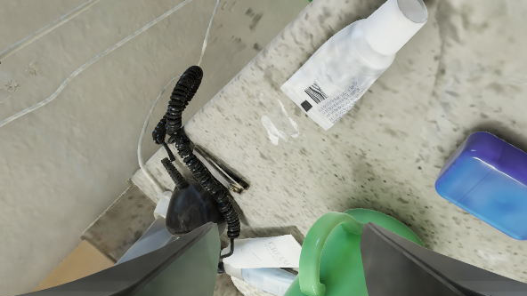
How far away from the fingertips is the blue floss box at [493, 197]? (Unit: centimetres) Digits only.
11.2
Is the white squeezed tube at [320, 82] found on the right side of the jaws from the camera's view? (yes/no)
yes
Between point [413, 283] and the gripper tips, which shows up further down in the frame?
point [413, 283]
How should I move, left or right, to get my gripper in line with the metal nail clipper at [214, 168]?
left
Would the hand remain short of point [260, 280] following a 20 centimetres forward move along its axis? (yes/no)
no
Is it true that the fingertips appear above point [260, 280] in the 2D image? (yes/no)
yes
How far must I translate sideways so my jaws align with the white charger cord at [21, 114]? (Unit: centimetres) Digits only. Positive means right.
-26.5
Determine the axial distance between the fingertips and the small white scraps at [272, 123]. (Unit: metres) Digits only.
0.133
